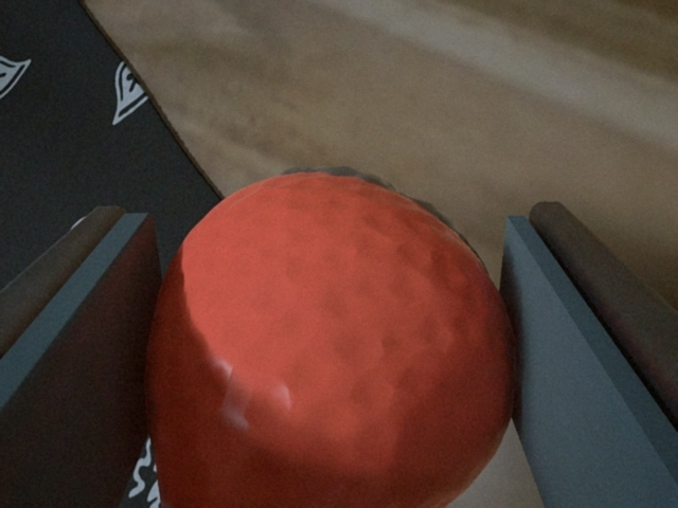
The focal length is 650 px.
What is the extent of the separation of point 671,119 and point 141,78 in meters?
0.135

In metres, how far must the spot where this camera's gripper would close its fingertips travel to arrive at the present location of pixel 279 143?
0.093

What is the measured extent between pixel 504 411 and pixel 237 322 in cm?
2.9

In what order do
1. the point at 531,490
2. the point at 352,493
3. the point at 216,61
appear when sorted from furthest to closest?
the point at 216,61 > the point at 531,490 > the point at 352,493

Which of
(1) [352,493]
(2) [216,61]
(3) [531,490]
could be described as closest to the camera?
(1) [352,493]

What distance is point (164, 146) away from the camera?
0.173 m

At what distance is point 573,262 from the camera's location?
2.37 inches

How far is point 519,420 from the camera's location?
0.069 meters

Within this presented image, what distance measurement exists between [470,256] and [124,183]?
0.133 meters

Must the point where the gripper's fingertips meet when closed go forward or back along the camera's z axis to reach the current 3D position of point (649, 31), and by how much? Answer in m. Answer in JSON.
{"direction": "forward", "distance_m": 0.059}

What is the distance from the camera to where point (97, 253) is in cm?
6.3

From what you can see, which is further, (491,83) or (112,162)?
(112,162)

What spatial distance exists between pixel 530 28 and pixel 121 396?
123 mm

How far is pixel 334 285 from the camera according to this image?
5.8 cm

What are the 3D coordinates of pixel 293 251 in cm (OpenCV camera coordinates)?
(-0.4, 0.0, 6.0)

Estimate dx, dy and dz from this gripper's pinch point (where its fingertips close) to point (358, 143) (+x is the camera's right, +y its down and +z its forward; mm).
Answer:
(6, -31, 79)

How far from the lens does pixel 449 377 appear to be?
5.9cm

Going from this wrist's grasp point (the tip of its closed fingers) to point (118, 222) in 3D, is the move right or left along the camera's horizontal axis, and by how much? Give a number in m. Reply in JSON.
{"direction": "left", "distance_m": 0.023}

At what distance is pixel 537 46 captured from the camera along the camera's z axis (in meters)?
0.145

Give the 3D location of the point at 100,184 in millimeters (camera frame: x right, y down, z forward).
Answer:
(-66, -19, 180)

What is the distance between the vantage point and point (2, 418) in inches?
1.62

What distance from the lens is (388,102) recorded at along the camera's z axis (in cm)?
15.5

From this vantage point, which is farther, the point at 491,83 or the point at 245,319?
the point at 491,83

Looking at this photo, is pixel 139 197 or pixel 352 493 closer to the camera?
pixel 352 493

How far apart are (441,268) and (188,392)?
0.085 ft

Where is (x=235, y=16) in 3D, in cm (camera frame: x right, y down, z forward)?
(-2.8, -6.4, 17.4)

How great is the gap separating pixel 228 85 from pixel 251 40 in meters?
0.013
